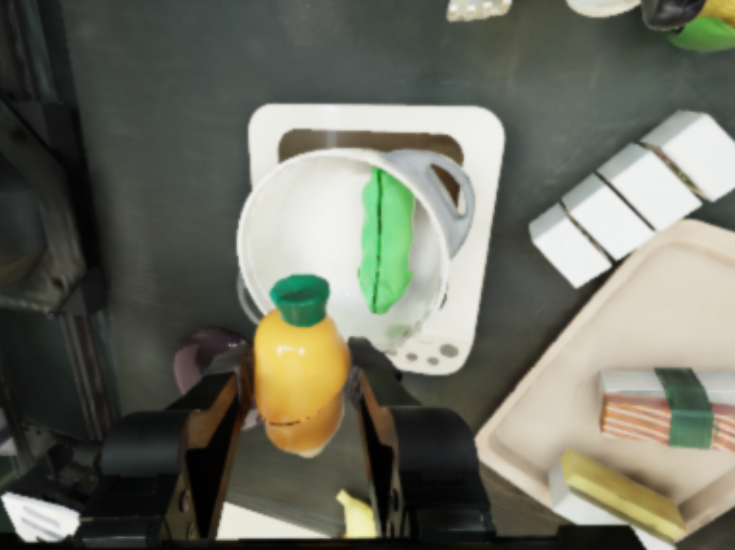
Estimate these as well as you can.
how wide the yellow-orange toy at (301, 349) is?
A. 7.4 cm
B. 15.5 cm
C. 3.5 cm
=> C. 3.5 cm
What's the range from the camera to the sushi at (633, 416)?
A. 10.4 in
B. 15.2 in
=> A. 10.4 in
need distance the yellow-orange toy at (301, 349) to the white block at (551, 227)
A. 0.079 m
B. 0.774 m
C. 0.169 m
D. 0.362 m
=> C. 0.169 m
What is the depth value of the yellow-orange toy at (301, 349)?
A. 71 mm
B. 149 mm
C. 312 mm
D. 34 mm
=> B. 149 mm
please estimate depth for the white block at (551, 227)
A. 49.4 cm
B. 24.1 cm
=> B. 24.1 cm
